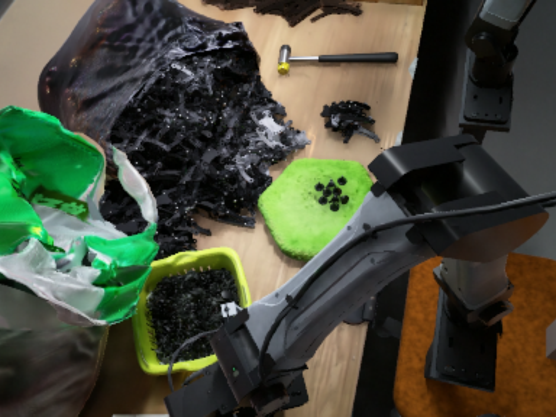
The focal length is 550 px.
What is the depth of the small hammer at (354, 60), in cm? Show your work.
Actual size: about 22.6 cm
Endpoints: (278, 60), (397, 60)
Size in the image = 397 - 278 = 119 px
Distance from the camera = focal length * actual size / size in the image = 550 * 22.6 / 119 = 104.5 cm
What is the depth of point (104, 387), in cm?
84.4
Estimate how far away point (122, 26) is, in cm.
96.9
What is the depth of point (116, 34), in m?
0.964
